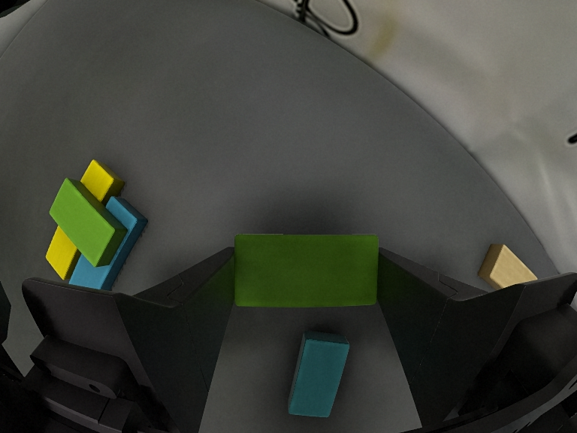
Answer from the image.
So how far is the short teal block located at column 328, row 357 from the green block located at column 267, row 262?
[a] 5 centimetres
[b] 8 centimetres
=> [b] 8 centimetres
Which is at a greater distance from the camera, the green block located at column 267, row 262 or the short teal block located at column 328, row 357?
[a] the green block
[b] the short teal block
=> [b] the short teal block
How far off is the surface at column 541, row 161 from whoever took this picture?
[a] 6 centimetres
[b] 12 centimetres
=> [b] 12 centimetres
What's the depth of the surface at column 395, row 281 in this frame?
[a] 9 centimetres
[b] 25 centimetres
[c] 15 centimetres
[d] 42 centimetres
=> [a] 9 centimetres
Of the two, the surface at column 363, row 428 and the surface at column 517, row 112, which is closest to the camera?
[a] the surface at column 363, row 428
[b] the surface at column 517, row 112
=> [b] the surface at column 517, row 112
Depth of the surface at column 352, row 429 from the viewer?
[a] 4 centimetres
[b] 15 centimetres
[c] 7 centimetres
[d] 31 centimetres
=> [b] 15 centimetres
